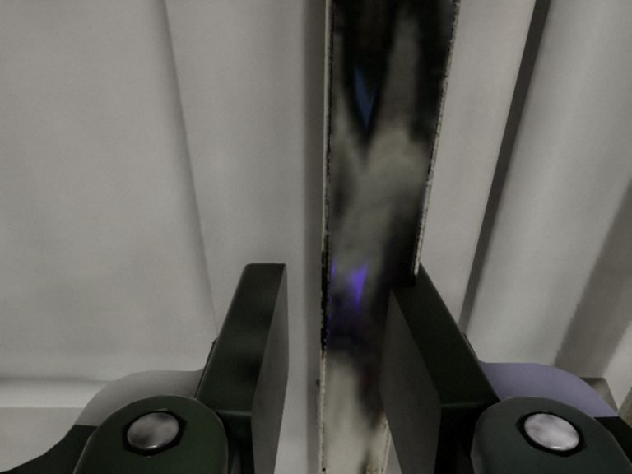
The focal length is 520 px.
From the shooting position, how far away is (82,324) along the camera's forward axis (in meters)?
0.14

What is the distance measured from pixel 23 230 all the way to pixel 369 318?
0.276 ft

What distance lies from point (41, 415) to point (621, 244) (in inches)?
5.98

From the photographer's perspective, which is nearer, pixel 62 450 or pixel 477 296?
pixel 62 450

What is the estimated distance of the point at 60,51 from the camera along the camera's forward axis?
9.3 cm

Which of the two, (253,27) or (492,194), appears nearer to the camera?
(253,27)

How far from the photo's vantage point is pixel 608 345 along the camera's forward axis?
0.13 meters

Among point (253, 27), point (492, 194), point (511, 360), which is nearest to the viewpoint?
point (253, 27)

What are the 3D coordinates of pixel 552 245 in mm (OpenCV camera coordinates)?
(50, 2, 109)

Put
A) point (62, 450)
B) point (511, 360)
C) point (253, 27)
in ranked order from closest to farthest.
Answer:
point (62, 450)
point (253, 27)
point (511, 360)

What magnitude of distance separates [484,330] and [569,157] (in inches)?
1.84

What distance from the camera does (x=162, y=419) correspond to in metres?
0.04

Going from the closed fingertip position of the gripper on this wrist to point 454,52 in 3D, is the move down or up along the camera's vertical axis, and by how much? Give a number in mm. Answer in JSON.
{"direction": "up", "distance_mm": 44}

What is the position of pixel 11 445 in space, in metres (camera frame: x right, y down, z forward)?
(-0.089, 0.061, 0.152)

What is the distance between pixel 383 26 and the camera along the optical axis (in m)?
0.05

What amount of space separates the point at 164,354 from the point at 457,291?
0.08 meters

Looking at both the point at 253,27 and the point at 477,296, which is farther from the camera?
the point at 477,296

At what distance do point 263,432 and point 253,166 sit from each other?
0.168 feet

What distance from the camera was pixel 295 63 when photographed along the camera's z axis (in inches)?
3.36

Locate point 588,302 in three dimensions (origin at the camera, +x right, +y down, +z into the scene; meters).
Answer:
(0.062, 0.015, 0.118)

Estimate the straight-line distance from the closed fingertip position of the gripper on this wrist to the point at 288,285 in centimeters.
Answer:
2.6

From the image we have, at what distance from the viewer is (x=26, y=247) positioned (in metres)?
0.12

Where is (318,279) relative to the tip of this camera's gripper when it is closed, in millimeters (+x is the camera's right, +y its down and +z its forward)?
(-2, -4, 23)

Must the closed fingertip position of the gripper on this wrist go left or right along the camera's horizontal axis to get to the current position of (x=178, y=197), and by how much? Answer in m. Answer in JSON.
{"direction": "left", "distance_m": 0.032}

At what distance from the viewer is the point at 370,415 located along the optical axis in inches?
3.66

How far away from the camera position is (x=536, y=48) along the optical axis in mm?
86

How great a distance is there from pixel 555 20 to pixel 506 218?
0.125 ft
